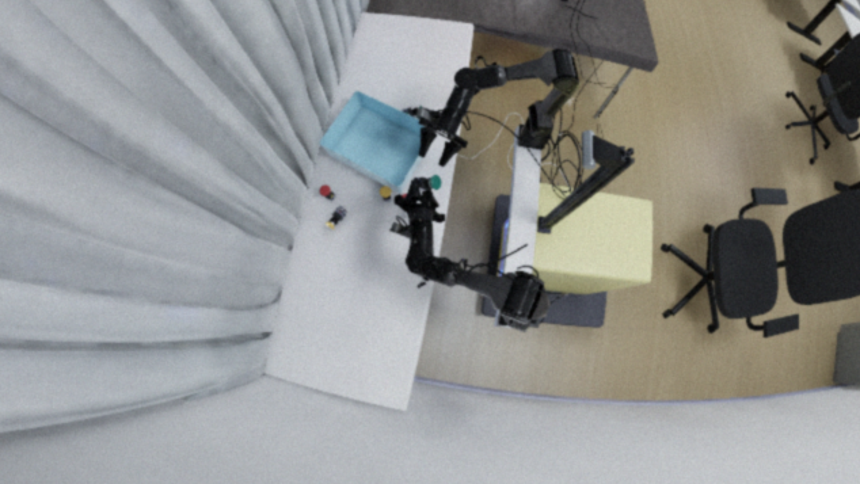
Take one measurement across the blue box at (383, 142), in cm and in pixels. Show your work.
Physical span ≈ 32.5 cm
Endpoints: (336, 116), (419, 162)
Span in pixels = √((419 − 336)² + (162 − 116)²) = 95 px
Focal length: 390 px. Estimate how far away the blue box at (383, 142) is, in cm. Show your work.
Depth = focal length × physical span ÷ span in pixels = 390 × 32.5 ÷ 95 = 133.4 cm
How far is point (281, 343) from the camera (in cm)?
119.5
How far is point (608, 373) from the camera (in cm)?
165.0
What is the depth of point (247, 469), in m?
0.507
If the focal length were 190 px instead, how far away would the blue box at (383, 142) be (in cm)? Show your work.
Depth = focal length × physical span ÷ span in pixels = 190 × 32.5 ÷ 95 = 65.0 cm
